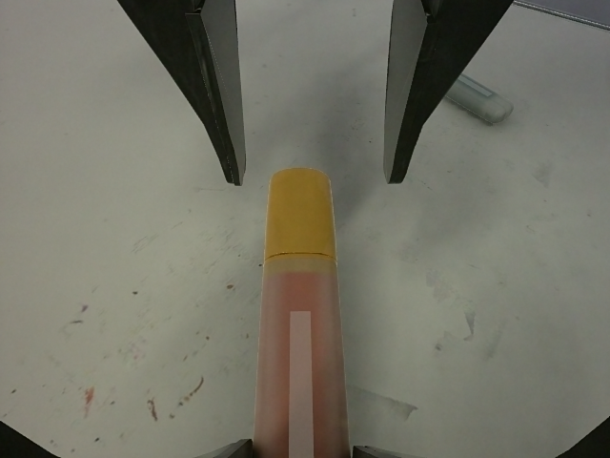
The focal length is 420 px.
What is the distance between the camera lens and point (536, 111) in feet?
1.048

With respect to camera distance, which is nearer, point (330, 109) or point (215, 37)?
point (215, 37)

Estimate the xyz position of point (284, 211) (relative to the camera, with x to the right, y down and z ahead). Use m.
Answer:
(-0.007, -0.006, 0.141)

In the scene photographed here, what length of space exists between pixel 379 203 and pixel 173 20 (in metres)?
0.167

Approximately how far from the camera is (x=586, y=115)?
0.318m

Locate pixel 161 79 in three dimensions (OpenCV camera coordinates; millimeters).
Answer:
(-110, -114, 323)

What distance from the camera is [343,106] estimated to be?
1.022ft

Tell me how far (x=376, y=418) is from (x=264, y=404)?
87 mm

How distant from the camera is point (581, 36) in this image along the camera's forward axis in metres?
0.403

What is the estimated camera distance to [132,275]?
0.691ft

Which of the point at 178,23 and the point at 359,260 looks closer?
the point at 178,23

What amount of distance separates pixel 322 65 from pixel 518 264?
0.220 meters

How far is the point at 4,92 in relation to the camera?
0.303m

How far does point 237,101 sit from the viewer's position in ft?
0.484

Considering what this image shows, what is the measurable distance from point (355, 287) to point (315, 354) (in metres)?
0.105

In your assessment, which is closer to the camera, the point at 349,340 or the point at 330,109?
the point at 349,340

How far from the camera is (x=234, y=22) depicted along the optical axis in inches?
5.90
